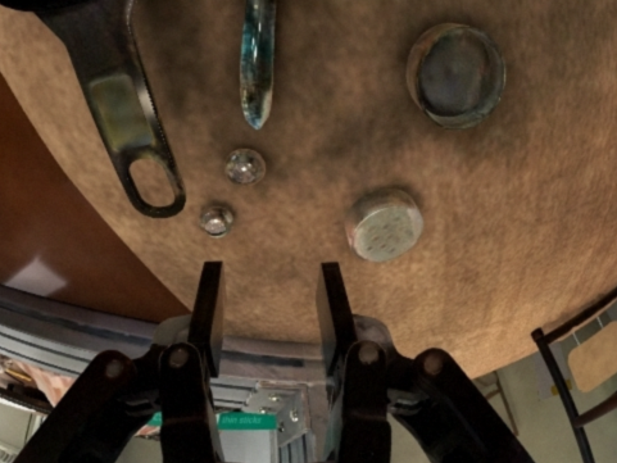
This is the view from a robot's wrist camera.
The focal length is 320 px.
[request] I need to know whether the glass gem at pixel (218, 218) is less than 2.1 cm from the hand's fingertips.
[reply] no
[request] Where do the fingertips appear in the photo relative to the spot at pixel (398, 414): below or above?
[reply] The fingertips appear above the spot at pixel (398, 414) in the photo.
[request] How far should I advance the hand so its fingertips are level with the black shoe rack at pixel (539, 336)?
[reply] 6.4 cm in the pointing direction.
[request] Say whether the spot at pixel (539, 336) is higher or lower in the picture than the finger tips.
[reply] In the picture, the spot at pixel (539, 336) appears lower than the finger tips.
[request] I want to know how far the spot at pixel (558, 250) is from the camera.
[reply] Its depth is about 19.1 cm.
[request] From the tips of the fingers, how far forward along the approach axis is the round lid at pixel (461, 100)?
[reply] Approx. 3.5 cm.
